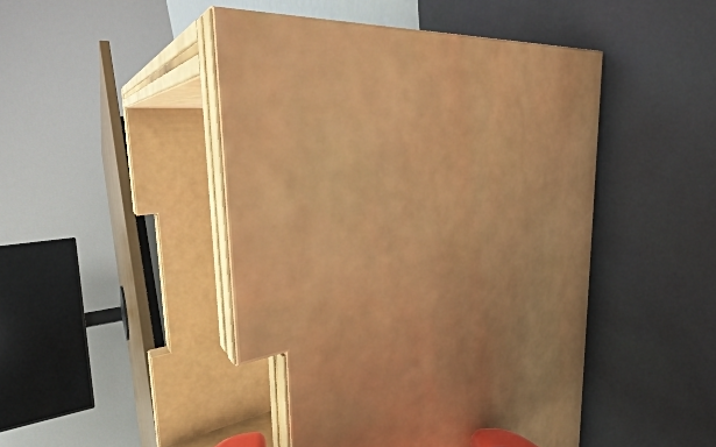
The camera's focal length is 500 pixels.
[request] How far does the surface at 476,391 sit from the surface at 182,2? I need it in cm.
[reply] roughly 39.4 cm
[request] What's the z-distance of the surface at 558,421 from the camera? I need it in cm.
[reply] roughly 9.4 cm
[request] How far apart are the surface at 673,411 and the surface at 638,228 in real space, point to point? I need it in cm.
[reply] roughly 3.0 cm
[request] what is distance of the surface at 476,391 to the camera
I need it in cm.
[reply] roughly 8.0 cm
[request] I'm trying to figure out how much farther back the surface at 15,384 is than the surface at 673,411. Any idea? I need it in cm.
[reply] roughly 153.6 cm
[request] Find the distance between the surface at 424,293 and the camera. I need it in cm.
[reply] roughly 7.1 cm
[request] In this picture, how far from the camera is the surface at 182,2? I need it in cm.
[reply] roughly 38.4 cm
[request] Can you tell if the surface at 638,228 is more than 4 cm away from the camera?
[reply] yes
